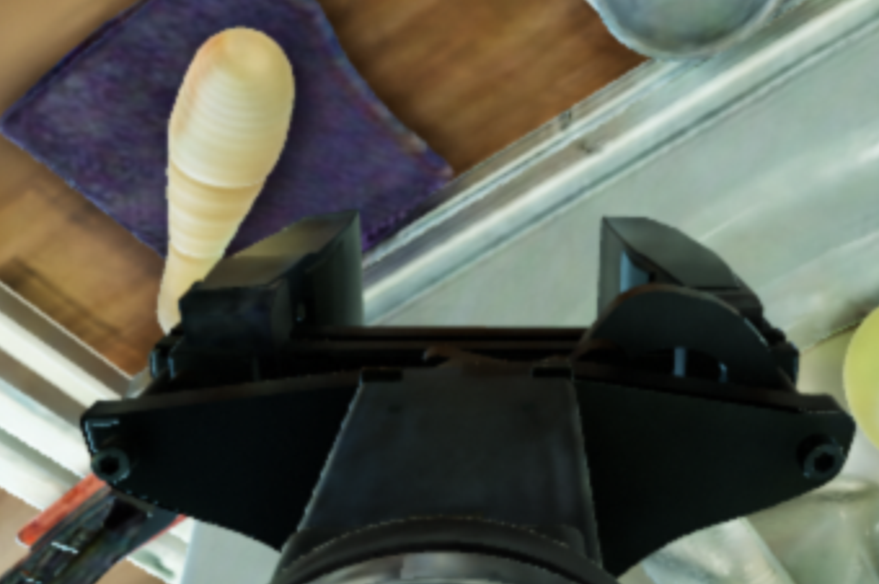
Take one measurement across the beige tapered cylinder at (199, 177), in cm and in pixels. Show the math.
Physical size ≈ 2.6 cm
Opposite edges: (168, 167), (255, 196)
Size in the image = √((255 - 168)² + (196 - 167)²) = 92 px
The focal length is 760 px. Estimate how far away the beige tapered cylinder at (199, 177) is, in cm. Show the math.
Distance from the camera = focal length · physical size / size in the image = 760 · 2.6 / 92 = 21.5 cm
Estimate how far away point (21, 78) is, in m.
0.240
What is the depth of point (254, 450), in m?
0.099
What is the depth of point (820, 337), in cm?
20.7
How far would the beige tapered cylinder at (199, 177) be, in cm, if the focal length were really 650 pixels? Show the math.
Distance from the camera = focal length · physical size / size in the image = 650 · 2.6 / 92 = 18.4 cm
